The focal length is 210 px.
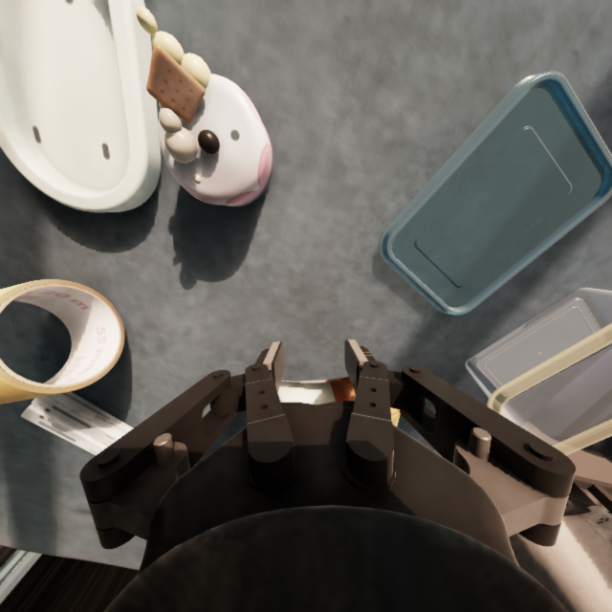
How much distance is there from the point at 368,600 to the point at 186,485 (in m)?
0.055

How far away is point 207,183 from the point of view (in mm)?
129

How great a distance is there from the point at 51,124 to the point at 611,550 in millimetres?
761

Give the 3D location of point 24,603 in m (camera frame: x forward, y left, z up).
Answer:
(0.451, 0.608, -0.643)

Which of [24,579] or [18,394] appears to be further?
[24,579]

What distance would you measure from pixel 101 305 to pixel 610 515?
73.7 centimetres

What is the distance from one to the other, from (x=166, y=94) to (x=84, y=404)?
0.328m

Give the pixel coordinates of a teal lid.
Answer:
(509, 181)

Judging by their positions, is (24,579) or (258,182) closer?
(258,182)

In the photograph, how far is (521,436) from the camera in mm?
64

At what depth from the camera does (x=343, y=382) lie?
0.152 metres

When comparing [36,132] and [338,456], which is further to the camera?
[36,132]

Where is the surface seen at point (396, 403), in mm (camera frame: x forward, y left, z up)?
(104, -45, -48)

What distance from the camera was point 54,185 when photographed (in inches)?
5.89

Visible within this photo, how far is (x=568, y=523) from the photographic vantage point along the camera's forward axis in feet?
1.023

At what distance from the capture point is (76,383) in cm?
16.5

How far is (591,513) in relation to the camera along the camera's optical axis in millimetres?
311

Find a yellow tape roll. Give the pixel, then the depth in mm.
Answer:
(100,355), 200 mm

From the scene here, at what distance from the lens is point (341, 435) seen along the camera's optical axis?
0.222ft
